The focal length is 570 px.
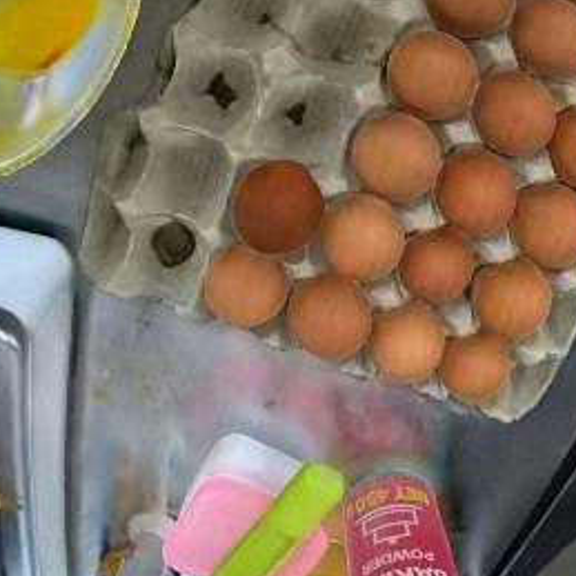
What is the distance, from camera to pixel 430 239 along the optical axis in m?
0.297

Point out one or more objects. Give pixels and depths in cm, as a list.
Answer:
- dark brown egg (290, 199): 27.5 cm
- green plastic utensil (292, 525): 31.7 cm

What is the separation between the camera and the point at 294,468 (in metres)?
0.379

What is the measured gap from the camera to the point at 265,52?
0.858 ft

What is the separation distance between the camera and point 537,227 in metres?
0.279

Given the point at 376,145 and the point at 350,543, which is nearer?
the point at 376,145

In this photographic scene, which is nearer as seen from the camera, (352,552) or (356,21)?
(356,21)

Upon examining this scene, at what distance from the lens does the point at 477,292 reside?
0.308m

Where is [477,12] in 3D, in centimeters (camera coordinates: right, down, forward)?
(8.5, -13.4, 23.9)

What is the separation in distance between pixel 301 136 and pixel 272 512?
21.8 centimetres

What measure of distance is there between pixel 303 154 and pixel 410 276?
89mm

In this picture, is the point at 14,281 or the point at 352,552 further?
the point at 352,552

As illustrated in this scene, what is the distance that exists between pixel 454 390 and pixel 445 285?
0.224 feet

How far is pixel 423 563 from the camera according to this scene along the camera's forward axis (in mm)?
307

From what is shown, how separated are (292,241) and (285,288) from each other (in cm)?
3.6

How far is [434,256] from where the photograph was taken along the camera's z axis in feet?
0.954

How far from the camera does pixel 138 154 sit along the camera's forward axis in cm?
31.7

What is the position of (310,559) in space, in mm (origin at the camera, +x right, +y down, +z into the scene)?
(12, 179, 347)
